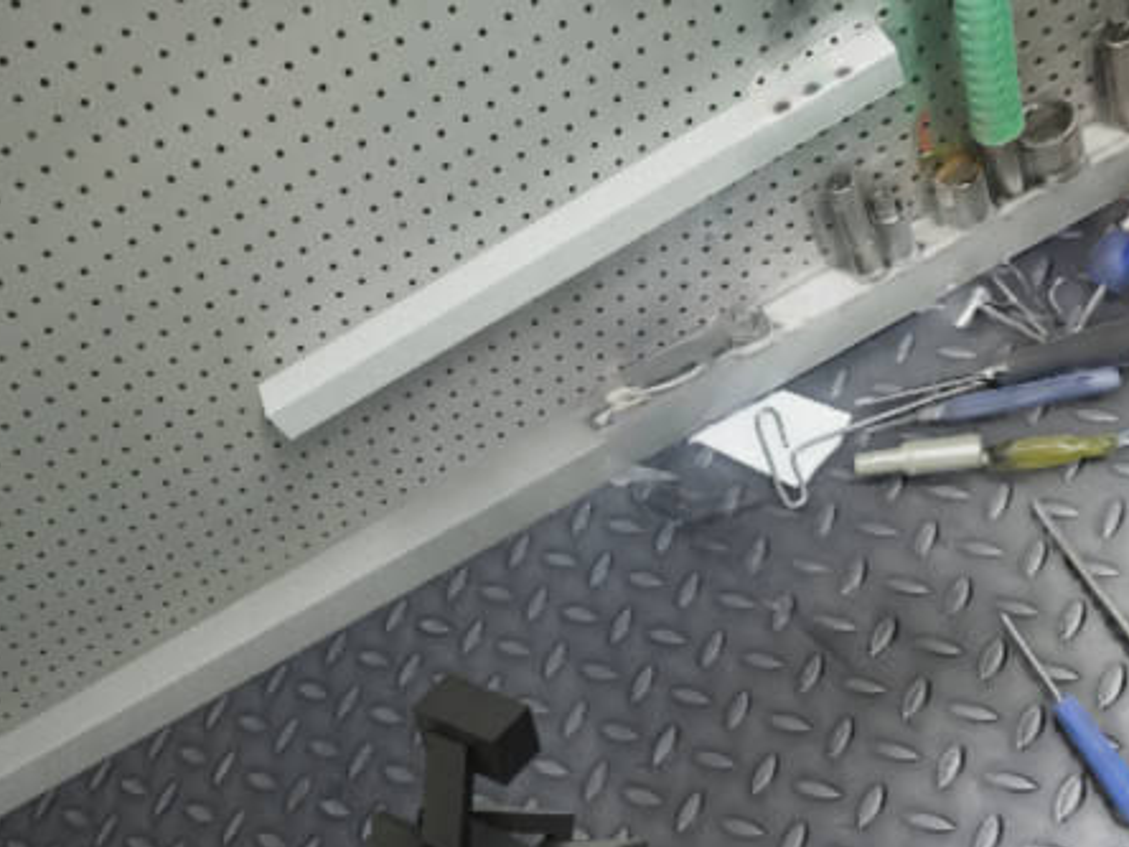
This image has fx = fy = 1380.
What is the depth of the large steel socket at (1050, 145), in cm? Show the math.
Actual span ≈ 5.3 cm
Opposite edges: (1050, 99), (1050, 187)
Span in pixels = 187 - 99 = 88 px
Depth = focal length · actual span / span in pixels = 1380 · 5.3 / 88 = 83.1 cm
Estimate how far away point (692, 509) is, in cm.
90.1
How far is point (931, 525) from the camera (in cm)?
83.2
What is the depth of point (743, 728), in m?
0.815
